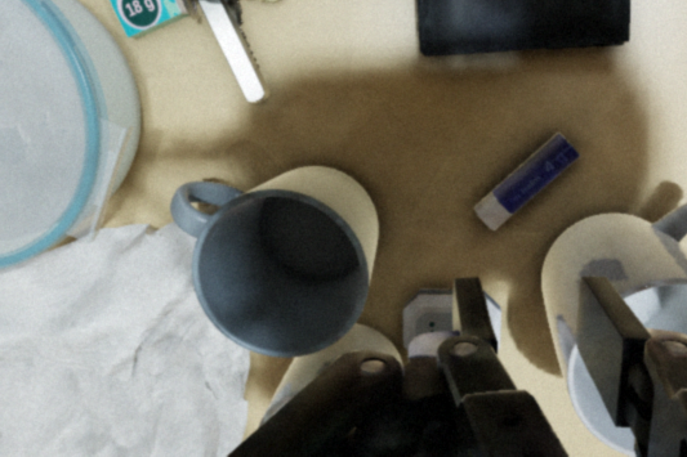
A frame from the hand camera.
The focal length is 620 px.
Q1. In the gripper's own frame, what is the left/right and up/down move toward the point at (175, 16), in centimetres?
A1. Go 16.3 cm left and 8.1 cm up.

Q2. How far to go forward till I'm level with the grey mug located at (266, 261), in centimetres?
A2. Something like 20.2 cm.

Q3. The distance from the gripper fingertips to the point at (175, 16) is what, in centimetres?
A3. Around 27.8 cm, I'd say.

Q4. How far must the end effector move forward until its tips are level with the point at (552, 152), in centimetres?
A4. Around 19.0 cm to go.

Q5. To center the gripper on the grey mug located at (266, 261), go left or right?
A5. From what I can see, left.

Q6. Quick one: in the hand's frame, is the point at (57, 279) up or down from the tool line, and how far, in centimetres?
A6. Go 7.5 cm down.

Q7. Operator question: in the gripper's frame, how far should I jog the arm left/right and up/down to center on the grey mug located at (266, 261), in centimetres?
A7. Go 12.0 cm left and 6.5 cm down.

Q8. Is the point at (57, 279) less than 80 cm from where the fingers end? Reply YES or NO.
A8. YES

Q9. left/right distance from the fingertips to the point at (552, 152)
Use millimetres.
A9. Just about 50 mm right.

